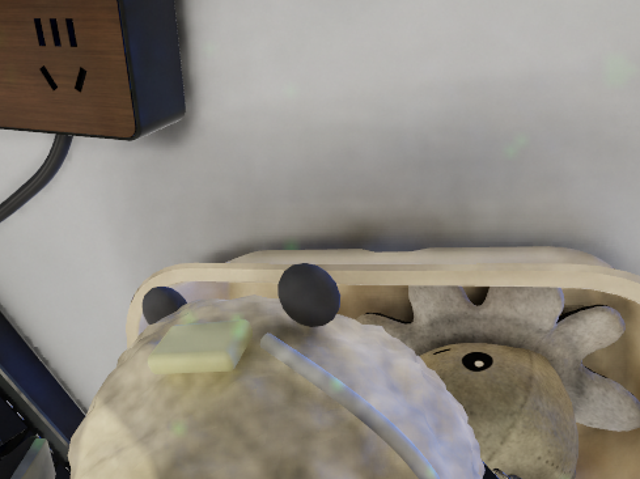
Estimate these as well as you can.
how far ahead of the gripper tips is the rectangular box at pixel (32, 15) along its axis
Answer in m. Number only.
0.119

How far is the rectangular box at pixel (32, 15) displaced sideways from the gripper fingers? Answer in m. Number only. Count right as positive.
-0.074

